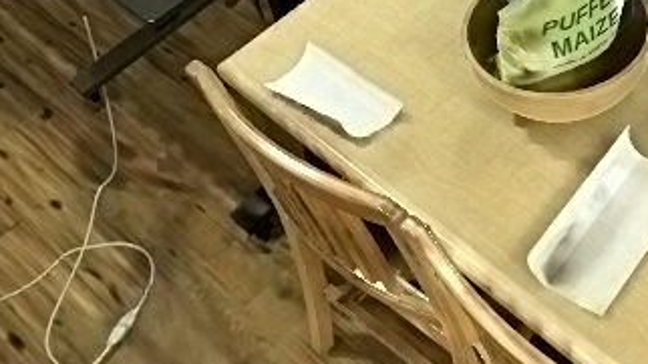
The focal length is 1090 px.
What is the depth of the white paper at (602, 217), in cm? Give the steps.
Real span ≈ 11.7 cm
Opposite edges: (573, 195), (645, 251)
Span in pixels = √((645 − 573)² + (251 − 195)²) = 91 px
Depth = focal length × real span ÷ span in pixels = 1090 × 11.7 ÷ 91 = 140.1 cm
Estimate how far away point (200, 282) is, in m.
2.46
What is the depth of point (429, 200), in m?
1.56
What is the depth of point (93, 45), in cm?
307.7
